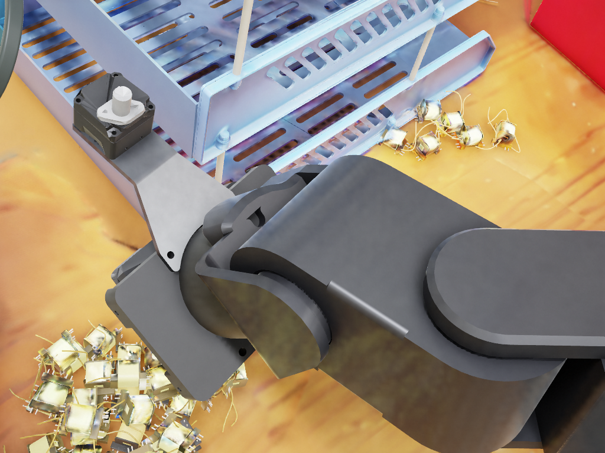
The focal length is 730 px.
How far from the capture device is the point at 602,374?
0.701ft

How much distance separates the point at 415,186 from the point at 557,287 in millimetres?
63

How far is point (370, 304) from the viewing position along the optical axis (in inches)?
8.94

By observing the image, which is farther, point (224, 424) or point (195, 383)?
point (224, 424)

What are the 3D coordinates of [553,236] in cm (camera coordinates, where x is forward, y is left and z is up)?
(23.2, -8.0, -0.3)

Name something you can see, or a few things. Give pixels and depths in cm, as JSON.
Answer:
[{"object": "heaped yellow coil", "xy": [129, 375], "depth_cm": 41.3}]

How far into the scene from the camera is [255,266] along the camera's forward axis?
25.4 centimetres

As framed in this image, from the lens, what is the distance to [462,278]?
0.220 m

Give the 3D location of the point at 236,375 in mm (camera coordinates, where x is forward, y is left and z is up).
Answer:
(427, 39, -87)

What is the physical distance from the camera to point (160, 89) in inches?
14.72

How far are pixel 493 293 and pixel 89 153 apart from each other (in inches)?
14.36

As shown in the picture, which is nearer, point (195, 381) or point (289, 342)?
point (289, 342)

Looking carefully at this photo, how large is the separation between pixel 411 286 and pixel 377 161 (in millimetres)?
56

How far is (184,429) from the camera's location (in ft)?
1.321

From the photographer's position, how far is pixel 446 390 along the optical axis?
0.225 m

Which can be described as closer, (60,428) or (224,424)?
(60,428)

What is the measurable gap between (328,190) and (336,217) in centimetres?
1.5

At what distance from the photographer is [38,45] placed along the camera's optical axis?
557 millimetres
